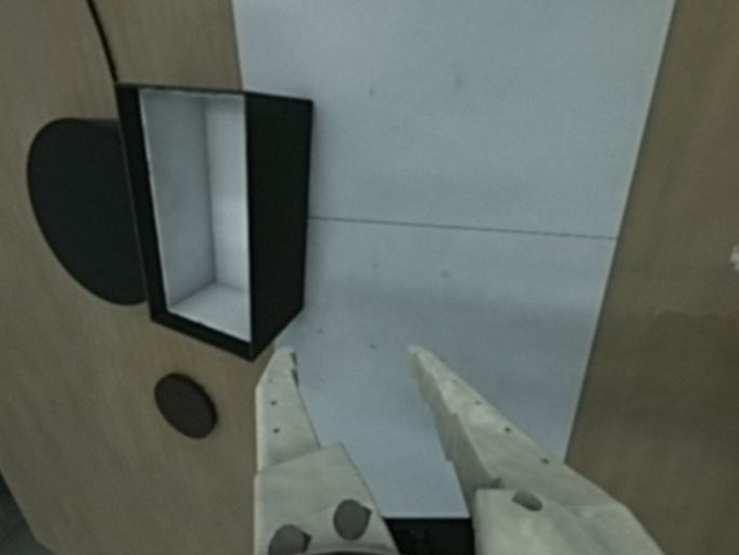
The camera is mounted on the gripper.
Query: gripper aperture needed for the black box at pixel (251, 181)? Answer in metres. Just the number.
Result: 0.104
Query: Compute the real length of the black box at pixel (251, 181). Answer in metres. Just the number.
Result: 0.151
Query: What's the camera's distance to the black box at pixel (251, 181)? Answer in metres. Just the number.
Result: 0.152
